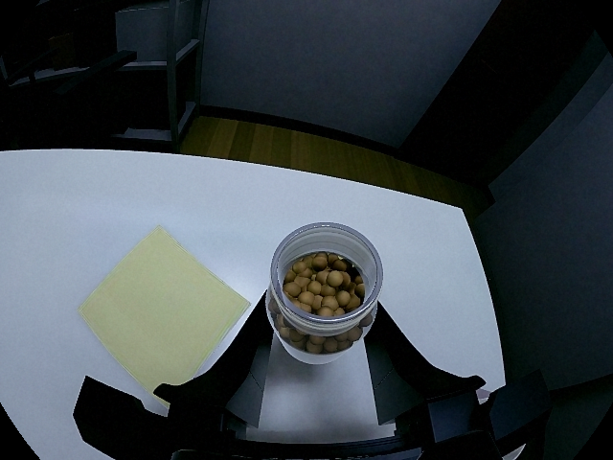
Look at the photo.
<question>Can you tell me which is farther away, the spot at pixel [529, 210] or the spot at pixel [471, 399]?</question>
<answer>The spot at pixel [529, 210], by depth.</answer>
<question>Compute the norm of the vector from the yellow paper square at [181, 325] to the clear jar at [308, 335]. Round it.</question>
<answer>Close to 0.14 metres.</answer>
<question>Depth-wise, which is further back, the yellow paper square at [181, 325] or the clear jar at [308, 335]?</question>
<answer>The yellow paper square is the more distant one.</answer>
